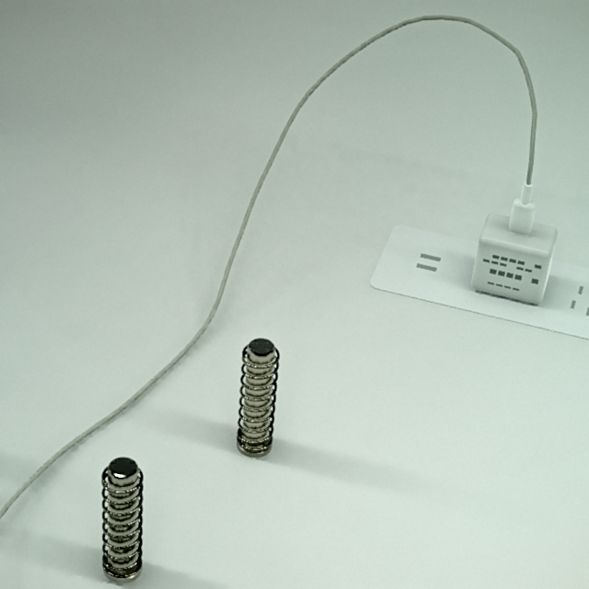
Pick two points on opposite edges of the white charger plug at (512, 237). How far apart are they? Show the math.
Real span ~ 3.6 cm
Edge pixels: (481, 231), (554, 247)
Span in pixels = sqrt((554 - 481)**2 + (247 - 231)**2) = 75 px
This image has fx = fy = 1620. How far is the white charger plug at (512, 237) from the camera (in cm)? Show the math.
Depth = focal length * real span / span in pixels = 1620 * 3.6 / 75 = 77.8 cm
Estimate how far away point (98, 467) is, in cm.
69.8
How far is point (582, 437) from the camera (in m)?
0.73
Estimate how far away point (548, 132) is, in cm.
93.3
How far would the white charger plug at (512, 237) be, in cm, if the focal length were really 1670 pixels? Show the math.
Depth = focal length * real span / span in pixels = 1670 * 3.6 / 75 = 80.2 cm
